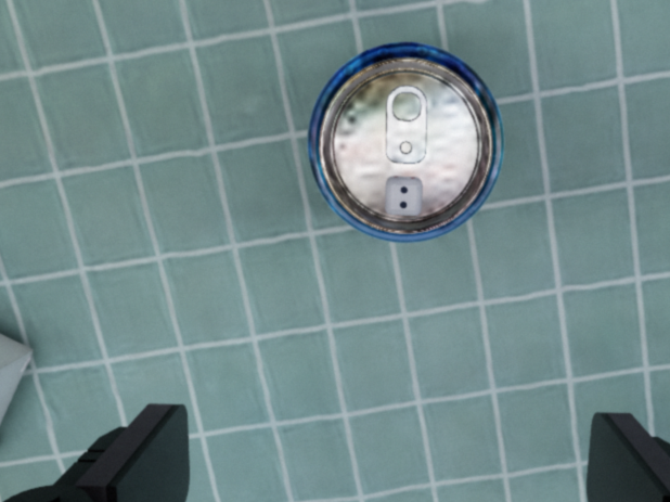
To line the gripper up with the small white die at column 401, row 190, it should move 0 cm right and 5 cm up.
The axial distance from the jaws to pixel column 631, row 72 is 18 cm.
The end effector points straight at pixel column 631, row 72 after shifting 11 cm right and 10 cm up.
